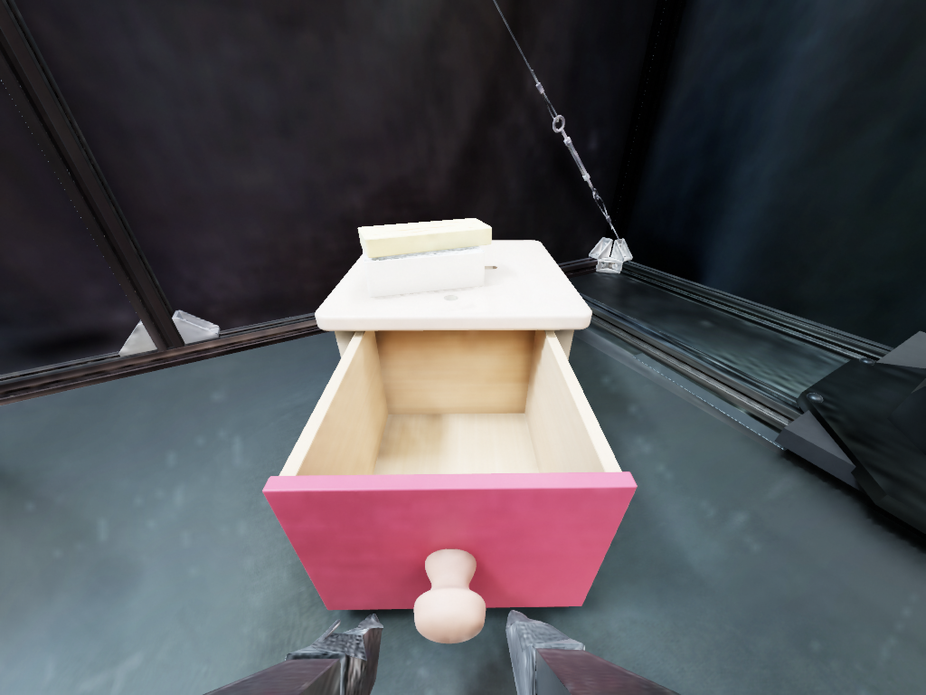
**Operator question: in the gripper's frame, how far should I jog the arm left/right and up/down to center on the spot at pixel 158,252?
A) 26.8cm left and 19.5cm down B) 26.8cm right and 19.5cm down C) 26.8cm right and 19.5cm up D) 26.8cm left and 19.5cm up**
D

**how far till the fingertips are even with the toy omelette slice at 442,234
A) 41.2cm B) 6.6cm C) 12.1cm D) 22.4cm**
B

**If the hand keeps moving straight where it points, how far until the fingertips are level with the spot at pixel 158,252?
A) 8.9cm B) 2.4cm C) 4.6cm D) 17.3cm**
D

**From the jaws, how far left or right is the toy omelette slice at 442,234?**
0.6cm left

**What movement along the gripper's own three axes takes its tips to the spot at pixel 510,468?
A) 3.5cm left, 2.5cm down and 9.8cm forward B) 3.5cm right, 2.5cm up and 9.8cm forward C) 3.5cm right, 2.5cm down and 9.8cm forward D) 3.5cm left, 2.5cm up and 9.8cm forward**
B

